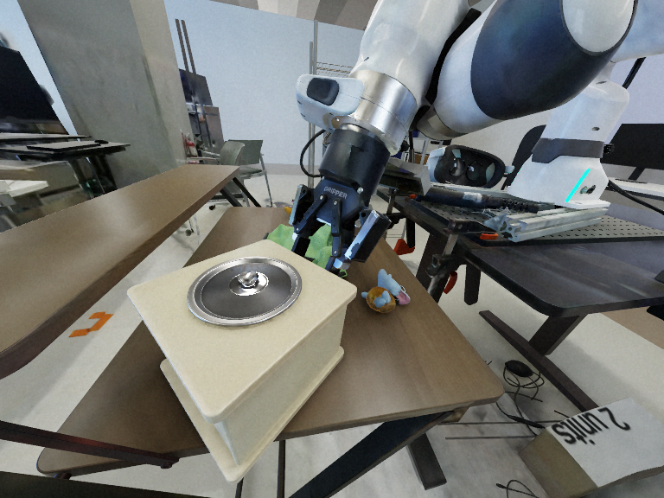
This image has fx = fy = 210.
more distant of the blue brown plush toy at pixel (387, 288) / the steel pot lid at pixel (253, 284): blue brown plush toy
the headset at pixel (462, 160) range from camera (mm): 657
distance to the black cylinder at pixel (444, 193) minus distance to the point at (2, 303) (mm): 395
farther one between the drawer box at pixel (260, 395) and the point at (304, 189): point at (304, 189)
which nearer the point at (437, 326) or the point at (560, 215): point at (437, 326)
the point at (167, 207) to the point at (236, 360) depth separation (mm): 174
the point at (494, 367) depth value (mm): 1024
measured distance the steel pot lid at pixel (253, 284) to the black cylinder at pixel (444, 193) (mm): 527
